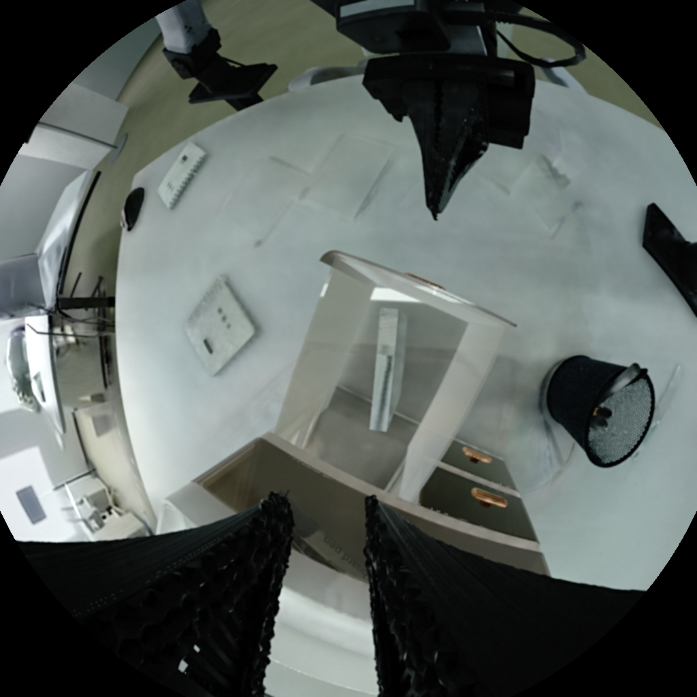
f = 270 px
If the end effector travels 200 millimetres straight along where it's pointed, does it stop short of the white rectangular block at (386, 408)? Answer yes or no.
no
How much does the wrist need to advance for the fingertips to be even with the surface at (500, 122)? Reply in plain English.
Still 45 millimetres.
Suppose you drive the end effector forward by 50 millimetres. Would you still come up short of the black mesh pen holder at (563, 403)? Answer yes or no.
yes
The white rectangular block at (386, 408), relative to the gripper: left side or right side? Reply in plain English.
Should be right.
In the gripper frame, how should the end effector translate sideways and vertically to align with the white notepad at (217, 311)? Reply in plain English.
Shift 164 millimetres left and 88 millimetres up.
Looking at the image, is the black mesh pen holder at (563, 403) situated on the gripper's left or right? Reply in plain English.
That's right.
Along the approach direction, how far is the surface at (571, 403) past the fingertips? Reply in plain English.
100 millimetres or so.
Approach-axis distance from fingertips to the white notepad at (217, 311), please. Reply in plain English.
250 millimetres from the fingertips.
